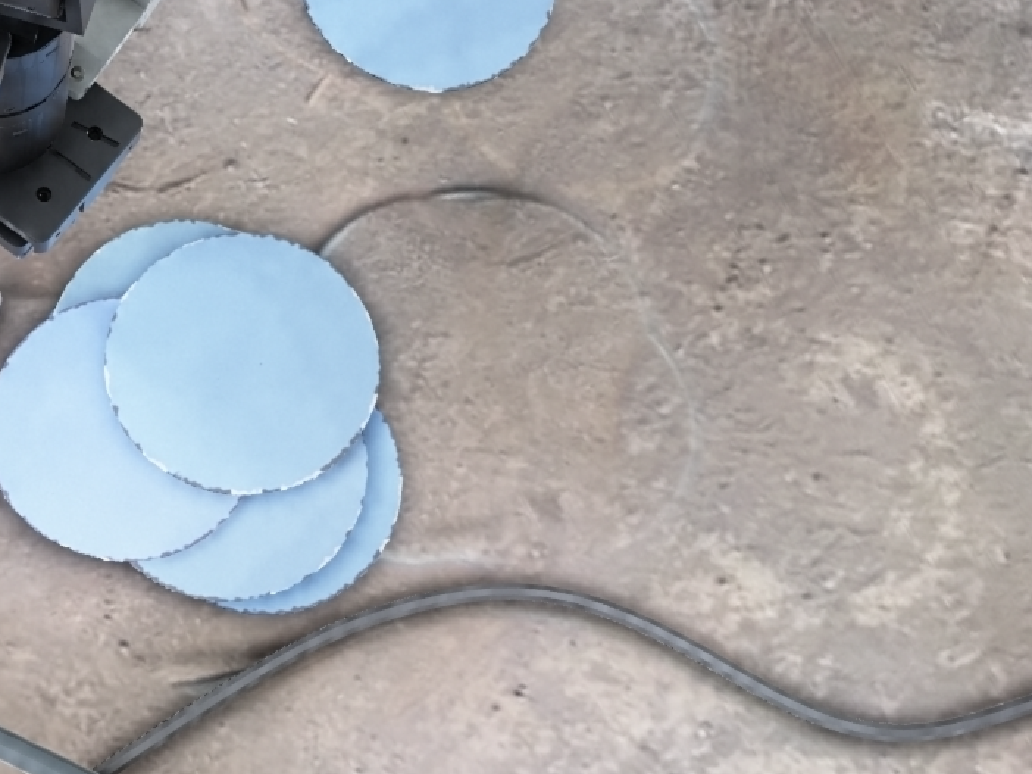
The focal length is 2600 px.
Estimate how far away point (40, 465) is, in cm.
109.7
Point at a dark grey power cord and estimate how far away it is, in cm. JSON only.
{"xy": [712, 664], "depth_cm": 109.0}
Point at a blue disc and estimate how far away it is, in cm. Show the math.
Pixel: (53, 442)
Opposite edges: (26, 335), (161, 557)
Apparent span = √((161 − 26)² + (557 − 335)²) = 260 px
Physical span ≈ 11.4 cm
Depth = focal length × physical span ÷ apparent span = 2600 × 11.4 ÷ 260 = 114.0 cm
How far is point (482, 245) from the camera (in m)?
1.145
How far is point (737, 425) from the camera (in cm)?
112.7
